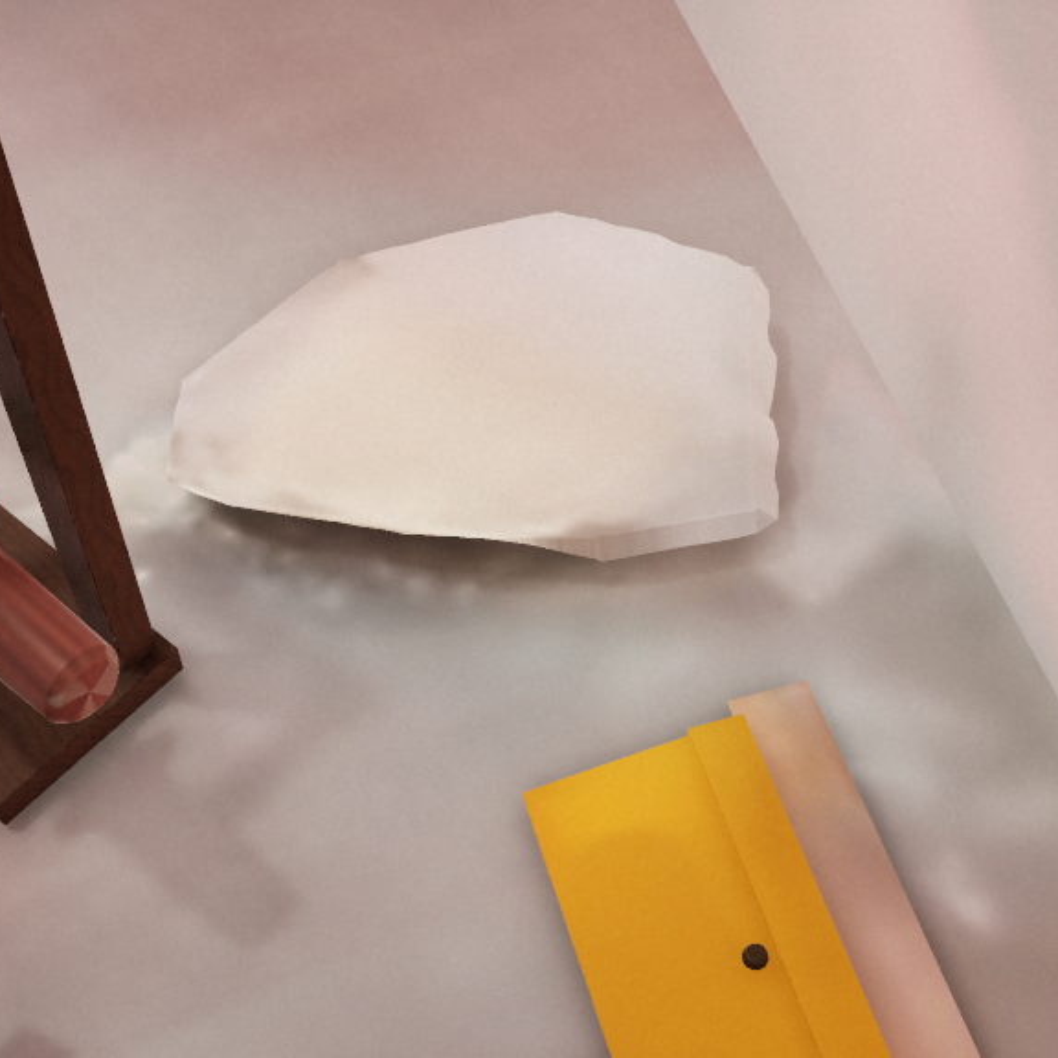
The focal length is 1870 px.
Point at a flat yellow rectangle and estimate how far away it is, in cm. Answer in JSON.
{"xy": [717, 884], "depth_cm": 65.5}
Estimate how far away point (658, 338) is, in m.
0.743
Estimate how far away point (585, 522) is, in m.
0.716
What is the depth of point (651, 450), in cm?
72.5
